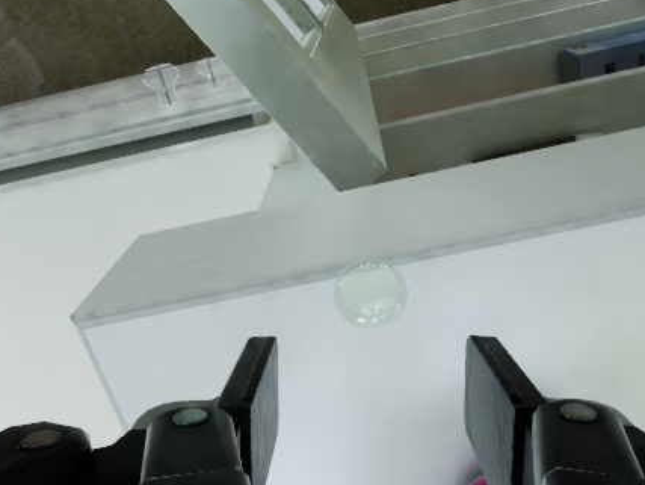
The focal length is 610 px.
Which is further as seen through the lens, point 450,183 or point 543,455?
point 450,183

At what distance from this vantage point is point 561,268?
0.514ft

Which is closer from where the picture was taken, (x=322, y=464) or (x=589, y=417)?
(x=589, y=417)

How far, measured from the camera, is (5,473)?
0.07 m

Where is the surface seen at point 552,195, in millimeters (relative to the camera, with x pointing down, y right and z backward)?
(-13, 63, -167)

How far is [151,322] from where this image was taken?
0.548 feet

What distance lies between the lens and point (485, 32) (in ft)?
3.39

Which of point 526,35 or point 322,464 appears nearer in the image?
point 322,464

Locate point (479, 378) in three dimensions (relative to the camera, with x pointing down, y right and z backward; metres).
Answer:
(0.026, 0.030, -0.116)

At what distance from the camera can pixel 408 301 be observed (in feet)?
0.53

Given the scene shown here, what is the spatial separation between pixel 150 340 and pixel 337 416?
0.188ft

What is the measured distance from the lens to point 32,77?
121.4 cm

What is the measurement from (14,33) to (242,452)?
1.30 meters

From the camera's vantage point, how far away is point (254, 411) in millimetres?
97

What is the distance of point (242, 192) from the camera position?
0.38m

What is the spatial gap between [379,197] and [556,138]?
15.29 inches

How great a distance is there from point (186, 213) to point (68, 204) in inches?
2.84

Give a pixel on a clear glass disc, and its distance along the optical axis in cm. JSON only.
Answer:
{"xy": [376, 299], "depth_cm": 15.3}
